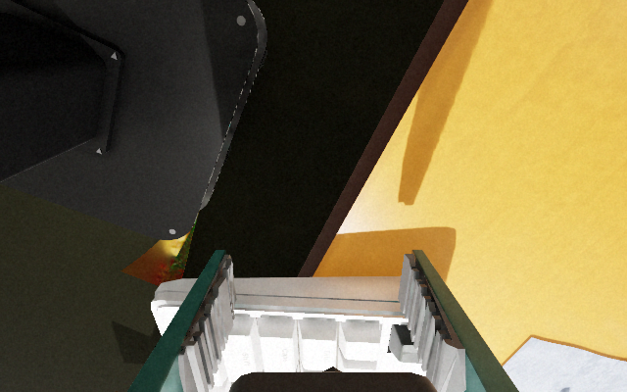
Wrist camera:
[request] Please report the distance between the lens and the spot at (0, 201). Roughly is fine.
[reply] ~99 centimetres.
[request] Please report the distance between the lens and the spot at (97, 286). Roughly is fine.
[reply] ~117 centimetres.
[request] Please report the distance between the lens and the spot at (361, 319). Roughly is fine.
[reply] ~13 centimetres.
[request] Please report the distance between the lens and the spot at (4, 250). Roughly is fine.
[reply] ~109 centimetres.
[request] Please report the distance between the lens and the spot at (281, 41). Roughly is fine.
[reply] ~77 centimetres.
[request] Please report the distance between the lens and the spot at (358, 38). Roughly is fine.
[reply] ~77 centimetres.
